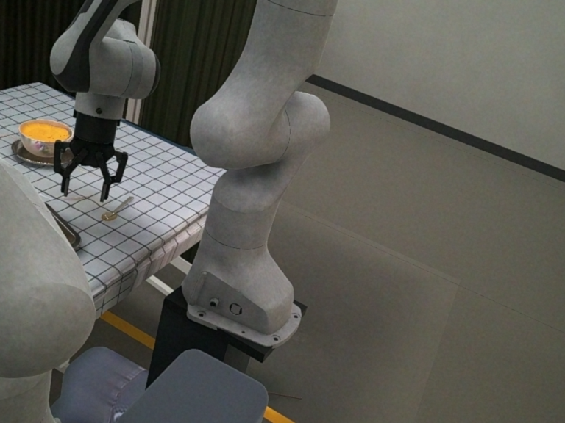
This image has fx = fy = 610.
For the bowl located at [40, 145] versus the spot at pixel [260, 156], the deeper object is the bowl located at [40, 145].
The depth of the spot at pixel [232, 72] is 89 cm.
Of the spot at pixel [159, 183] and the spot at pixel [315, 6], the one with the larger depth is the spot at pixel [159, 183].
Measured from the camera, the spot at pixel [68, 286] is 46 cm away.
